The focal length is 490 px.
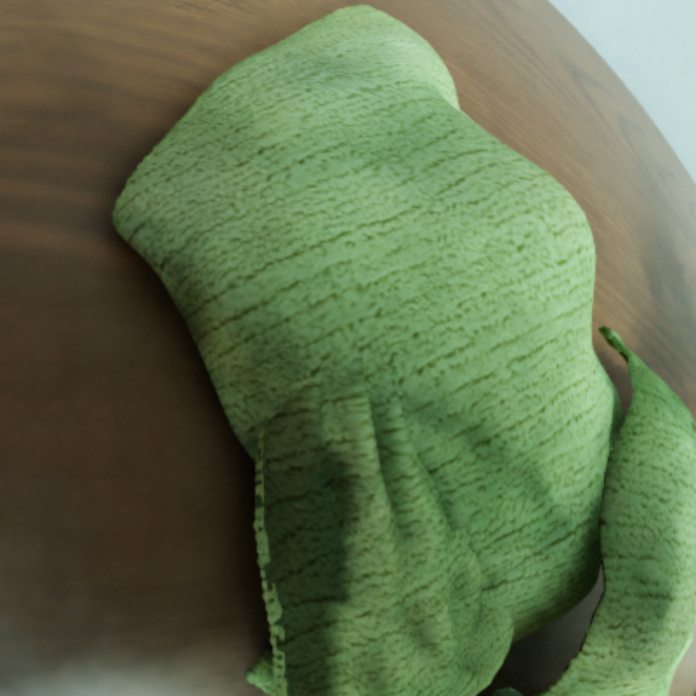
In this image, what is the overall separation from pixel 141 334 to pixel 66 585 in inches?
2.38

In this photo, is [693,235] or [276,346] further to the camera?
[693,235]

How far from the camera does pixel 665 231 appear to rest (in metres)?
0.396

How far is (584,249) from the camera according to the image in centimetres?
10.6

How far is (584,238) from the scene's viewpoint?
0.106 m

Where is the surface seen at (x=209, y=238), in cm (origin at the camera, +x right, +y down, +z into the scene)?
(-2.9, -2.4, 9.9)

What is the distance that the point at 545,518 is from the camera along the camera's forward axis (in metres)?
0.112

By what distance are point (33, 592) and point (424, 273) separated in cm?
10.9

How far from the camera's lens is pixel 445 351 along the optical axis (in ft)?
0.327

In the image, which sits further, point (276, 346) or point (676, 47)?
point (676, 47)

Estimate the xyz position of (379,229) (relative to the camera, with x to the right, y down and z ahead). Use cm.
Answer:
(0.6, -2.5, 10.2)

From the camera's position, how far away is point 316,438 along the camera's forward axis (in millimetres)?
99

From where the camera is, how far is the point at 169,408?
4.33 inches

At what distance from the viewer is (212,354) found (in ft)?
0.363

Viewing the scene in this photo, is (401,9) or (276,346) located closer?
(276,346)

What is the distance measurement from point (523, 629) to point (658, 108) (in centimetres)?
61.3

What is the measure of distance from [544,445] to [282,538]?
0.067m

